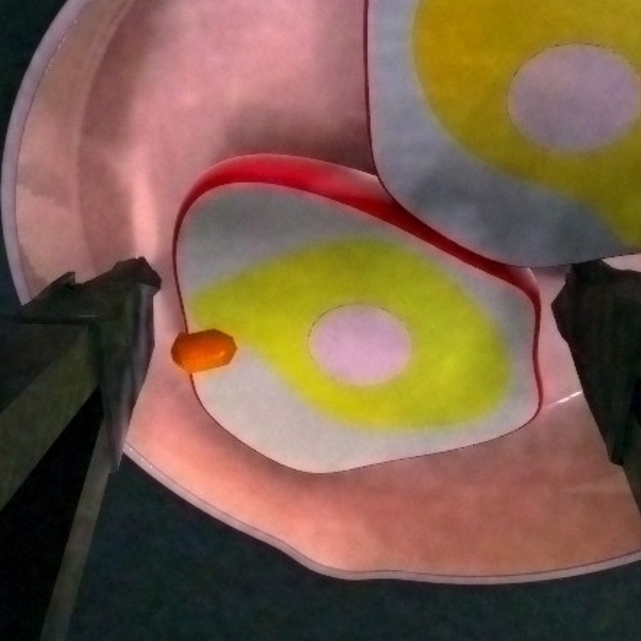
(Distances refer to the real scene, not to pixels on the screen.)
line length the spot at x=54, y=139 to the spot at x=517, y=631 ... 0.149 m
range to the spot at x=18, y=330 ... 0.114 m
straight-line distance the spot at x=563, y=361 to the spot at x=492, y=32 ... 0.072 m
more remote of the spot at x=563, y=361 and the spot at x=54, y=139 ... The spot at x=563, y=361
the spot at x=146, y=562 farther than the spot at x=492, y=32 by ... 0.123 m
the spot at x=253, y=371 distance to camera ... 0.152 m
